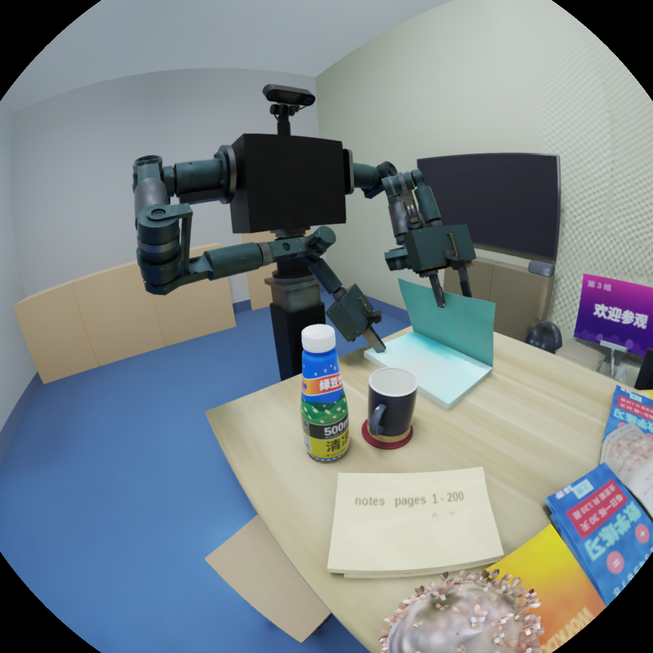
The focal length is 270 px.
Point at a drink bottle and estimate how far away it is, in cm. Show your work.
Location: (327, 427)
Edges: (299, 406), (346, 402)
Apparent size = sqrt((346 - 299)^2 + (406 - 402)^2) = 47 px
Actual size: about 6.5 cm
Distance from the camera = focal length * actual size / apparent size = 270 * 6.5 / 47 = 37.3 cm
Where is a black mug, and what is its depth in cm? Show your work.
Location: (384, 382)
Edges: (367, 402), (414, 407)
Apparent size = sqrt((414 - 367)^2 + (407 - 402)^2) = 47 px
Actual size: about 7.4 cm
Distance from the camera = focal length * actual size / apparent size = 270 * 7.4 / 47 = 42.5 cm
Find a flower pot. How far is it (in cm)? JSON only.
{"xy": [448, 608], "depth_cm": 9.0}
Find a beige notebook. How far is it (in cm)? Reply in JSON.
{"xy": [403, 519], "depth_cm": 25.7}
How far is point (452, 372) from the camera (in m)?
0.558
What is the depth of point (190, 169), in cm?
52.6
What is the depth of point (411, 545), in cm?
22.3
